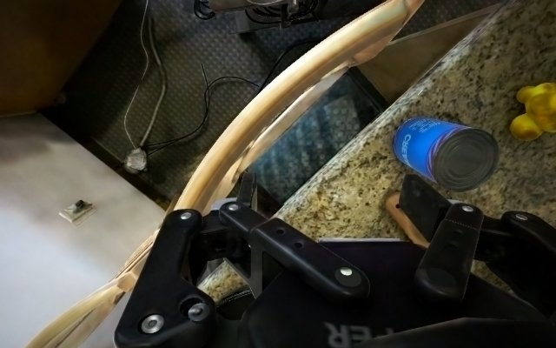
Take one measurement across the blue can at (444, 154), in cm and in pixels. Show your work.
Actual size: about 7.4 cm
Edges: (438, 184), (451, 123)
Size in the image = sqrt((451 - 438)^2 + (184 - 123)^2) = 62 px
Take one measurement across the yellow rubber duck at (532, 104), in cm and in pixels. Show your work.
Actual size: about 7.2 cm
Edges: (532, 86), (532, 139)
Size in the image = 139 - 86 = 53 px
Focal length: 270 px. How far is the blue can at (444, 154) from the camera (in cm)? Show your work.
Distance from the camera = focal length * actual size / size in the image = 270 * 7.4 / 62 = 32.2 cm
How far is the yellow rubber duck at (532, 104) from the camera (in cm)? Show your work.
Distance from the camera = focal length * actual size / size in the image = 270 * 7.2 / 53 = 36.7 cm
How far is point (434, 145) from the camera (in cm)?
31.0
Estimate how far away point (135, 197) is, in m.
1.31
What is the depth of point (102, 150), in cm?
136.1
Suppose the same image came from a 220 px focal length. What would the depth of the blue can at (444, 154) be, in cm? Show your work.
Distance from the camera = focal length * actual size / size in the image = 220 * 7.4 / 62 = 26.3 cm
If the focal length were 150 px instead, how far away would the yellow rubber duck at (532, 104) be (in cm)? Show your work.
Distance from the camera = focal length * actual size / size in the image = 150 * 7.2 / 53 = 20.4 cm
